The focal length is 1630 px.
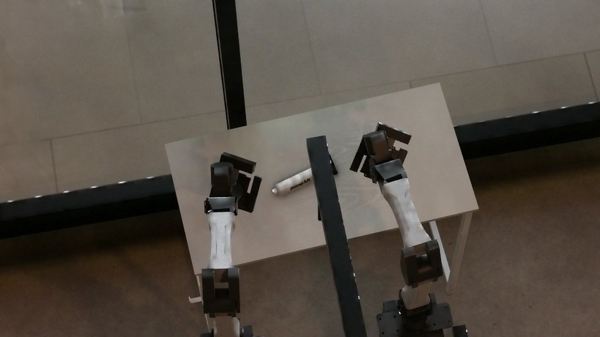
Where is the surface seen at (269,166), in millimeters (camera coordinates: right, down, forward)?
(-84, -6, 4550)

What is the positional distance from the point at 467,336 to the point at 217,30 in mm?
1299

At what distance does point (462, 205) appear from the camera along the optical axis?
4.498 meters

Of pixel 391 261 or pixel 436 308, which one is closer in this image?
pixel 436 308

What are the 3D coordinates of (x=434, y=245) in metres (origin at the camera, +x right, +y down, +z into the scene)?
(0.326, 0.187, 3.956)

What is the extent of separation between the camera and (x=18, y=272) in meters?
5.214

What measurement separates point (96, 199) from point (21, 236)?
30.0 centimetres

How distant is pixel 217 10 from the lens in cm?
414.9

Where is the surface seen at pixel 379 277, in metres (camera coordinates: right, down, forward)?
(0.255, 0.348, 5.196)

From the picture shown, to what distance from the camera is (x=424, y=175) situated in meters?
4.534

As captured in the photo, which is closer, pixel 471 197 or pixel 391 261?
pixel 471 197

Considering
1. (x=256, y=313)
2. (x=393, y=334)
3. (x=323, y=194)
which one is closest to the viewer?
(x=323, y=194)

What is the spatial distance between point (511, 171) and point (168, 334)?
1236mm

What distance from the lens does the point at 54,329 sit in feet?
16.854

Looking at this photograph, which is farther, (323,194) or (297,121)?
(297,121)

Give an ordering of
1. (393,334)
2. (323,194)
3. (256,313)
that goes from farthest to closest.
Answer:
(256,313)
(393,334)
(323,194)

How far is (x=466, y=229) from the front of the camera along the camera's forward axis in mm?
4650

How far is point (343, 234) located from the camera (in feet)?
10.640

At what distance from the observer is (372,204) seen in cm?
450.1

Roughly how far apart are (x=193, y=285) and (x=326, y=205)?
1.986 metres

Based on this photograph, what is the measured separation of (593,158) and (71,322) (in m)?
1.775

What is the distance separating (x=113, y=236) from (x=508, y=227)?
1.273m

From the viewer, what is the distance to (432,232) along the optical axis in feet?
17.004
